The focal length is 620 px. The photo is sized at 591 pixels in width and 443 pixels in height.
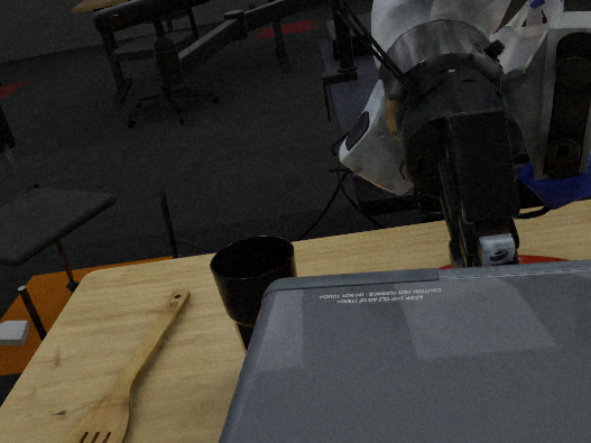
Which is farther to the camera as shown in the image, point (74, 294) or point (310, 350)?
point (74, 294)

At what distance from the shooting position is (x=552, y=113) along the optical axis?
0.423m

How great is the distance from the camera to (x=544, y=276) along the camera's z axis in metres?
0.251

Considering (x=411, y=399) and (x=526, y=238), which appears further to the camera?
(x=526, y=238)

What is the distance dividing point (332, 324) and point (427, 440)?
69 mm

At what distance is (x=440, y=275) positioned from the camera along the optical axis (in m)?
0.263

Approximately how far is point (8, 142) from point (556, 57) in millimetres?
1843

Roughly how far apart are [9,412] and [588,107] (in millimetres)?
594

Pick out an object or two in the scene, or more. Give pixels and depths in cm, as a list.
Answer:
- wooden spatula (111, 425): 57.0 cm

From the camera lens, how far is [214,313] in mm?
723

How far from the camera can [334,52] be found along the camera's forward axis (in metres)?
1.655

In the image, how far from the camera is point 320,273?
30.06 inches

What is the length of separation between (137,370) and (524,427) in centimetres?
51.2

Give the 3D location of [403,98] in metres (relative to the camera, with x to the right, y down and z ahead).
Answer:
(0.075, -0.086, 0.434)

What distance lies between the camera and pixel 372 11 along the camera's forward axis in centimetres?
53.0

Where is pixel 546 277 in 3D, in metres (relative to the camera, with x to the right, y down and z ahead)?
(0.100, 0.022, 0.250)

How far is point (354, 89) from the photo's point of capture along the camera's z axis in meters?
1.402

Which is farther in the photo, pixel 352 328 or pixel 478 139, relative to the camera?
pixel 478 139
